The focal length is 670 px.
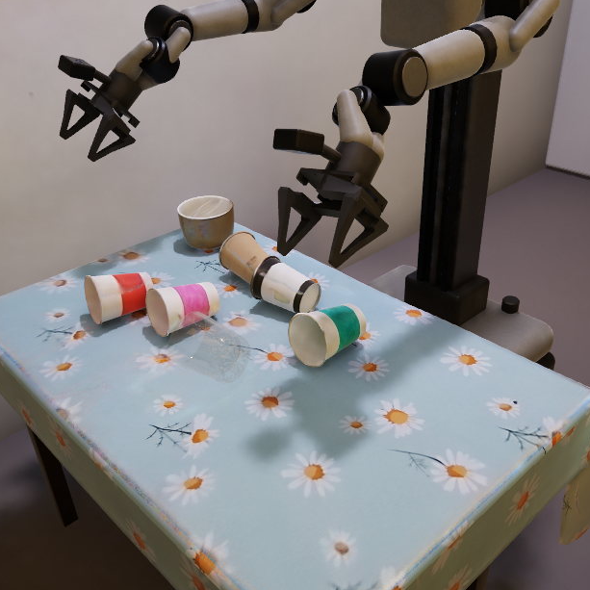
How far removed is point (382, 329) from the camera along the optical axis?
3.308ft

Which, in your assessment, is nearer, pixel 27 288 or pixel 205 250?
pixel 27 288

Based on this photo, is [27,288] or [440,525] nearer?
[440,525]

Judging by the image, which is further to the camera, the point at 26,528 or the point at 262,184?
the point at 262,184

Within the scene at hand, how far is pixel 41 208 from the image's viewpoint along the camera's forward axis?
1.442 metres

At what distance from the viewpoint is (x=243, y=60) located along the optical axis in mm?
1655

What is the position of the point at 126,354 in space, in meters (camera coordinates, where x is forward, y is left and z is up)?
(0.980, 0.245, -0.087)

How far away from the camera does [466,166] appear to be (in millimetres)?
1381

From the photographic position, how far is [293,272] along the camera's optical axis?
1.041m

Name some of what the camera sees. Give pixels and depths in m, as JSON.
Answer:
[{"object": "ceramic mug", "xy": [215, 221], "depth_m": 1.217}, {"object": "white paper cup", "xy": [277, 275], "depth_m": 1.037}, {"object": "clear tumbler", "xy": [203, 346], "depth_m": 0.886}]

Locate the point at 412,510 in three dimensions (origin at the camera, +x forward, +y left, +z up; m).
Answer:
(0.710, -0.125, -0.230)

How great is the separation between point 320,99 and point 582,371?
1.002 meters

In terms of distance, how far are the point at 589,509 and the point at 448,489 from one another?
0.442 meters

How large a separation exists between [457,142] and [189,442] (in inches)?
33.51

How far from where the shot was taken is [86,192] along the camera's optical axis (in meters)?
1.498

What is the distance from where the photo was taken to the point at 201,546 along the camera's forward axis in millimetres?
682

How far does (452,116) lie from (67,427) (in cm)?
94.3

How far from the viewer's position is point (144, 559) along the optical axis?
4.159ft
